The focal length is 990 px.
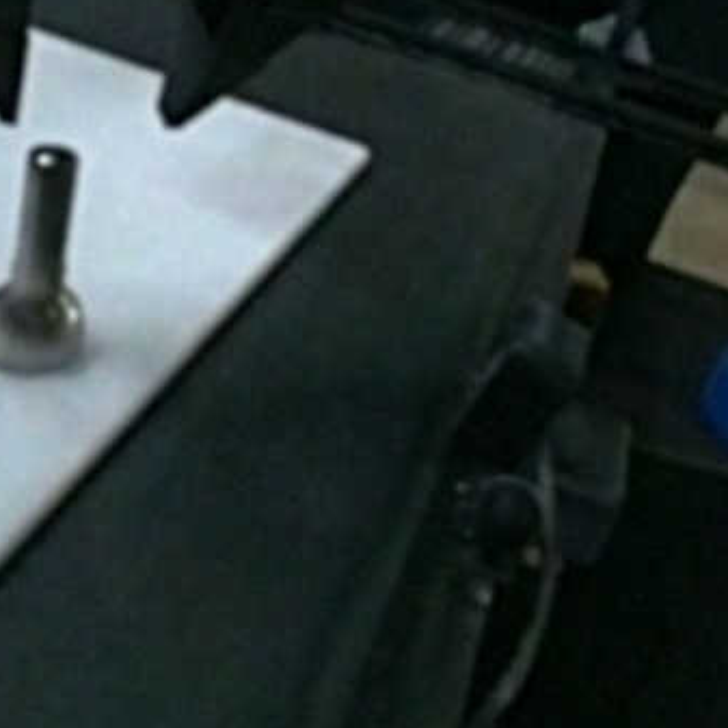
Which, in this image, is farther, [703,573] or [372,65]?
[703,573]

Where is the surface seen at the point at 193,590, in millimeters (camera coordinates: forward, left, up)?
(284, 44, -58)

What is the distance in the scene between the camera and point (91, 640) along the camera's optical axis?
26.6cm

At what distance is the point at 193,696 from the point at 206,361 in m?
0.135

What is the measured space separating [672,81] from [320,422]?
0.628m

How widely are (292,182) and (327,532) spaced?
0.222 metres

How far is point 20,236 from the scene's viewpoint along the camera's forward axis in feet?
1.015

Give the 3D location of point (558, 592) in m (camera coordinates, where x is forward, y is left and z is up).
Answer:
(0.830, -0.161, -0.183)

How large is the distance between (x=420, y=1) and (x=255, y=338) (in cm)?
58.9

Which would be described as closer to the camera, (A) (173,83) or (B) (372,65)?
(A) (173,83)

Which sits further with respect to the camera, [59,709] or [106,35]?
[106,35]

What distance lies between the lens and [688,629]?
0.834 meters

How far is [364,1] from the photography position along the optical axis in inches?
33.16

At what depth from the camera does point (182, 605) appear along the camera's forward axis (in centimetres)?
28.0

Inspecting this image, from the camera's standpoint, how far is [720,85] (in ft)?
2.775

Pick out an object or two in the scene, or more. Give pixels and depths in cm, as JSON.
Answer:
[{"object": "shiny metal knob", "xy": [42, 307], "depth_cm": 31.9}]

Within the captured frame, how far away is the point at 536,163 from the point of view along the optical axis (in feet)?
2.020

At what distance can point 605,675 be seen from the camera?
0.871m
